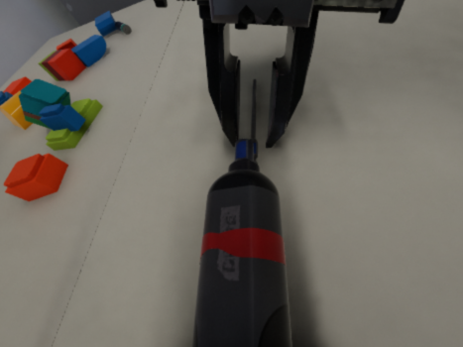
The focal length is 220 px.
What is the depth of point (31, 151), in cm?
25.5
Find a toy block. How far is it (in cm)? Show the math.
Position in the image: (66, 120)
Endpoints: (69, 105), (77, 144)
Apparent size = √((77 - 69)² + (144 - 105)²) = 40 px
Physical size ≈ 4.0 cm
Distance from the camera = focal length × physical size / apparent size = 220 × 4.0 / 40 = 22.0 cm
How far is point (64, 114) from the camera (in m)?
0.218
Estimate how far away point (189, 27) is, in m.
0.320
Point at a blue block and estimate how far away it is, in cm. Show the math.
Position in the image: (90, 54)
Endpoints: (79, 58), (105, 41)
Apparent size = √((105 - 79)² + (58 - 41)²) = 31 px
Physical size ≈ 4.8 cm
Distance from the camera = focal length × physical size / apparent size = 220 × 4.8 / 31 = 34.1 cm
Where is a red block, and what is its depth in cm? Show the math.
Position in the image: (70, 63)
Endpoints: (51, 52), (74, 79)
Apparent size = √((74 - 51)² + (79 - 52)²) = 35 px
Physical size ≈ 5.1 cm
Distance from the camera = focal length × physical size / apparent size = 220 × 5.1 / 35 = 32.1 cm
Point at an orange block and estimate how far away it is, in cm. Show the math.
Position in the image: (50, 172)
Endpoints: (25, 200), (44, 154)
Apparent size = √((44 - 25)² + (200 - 154)²) = 50 px
Physical size ≈ 4.4 cm
Distance from the camera = focal length × physical size / apparent size = 220 × 4.4 / 50 = 19.4 cm
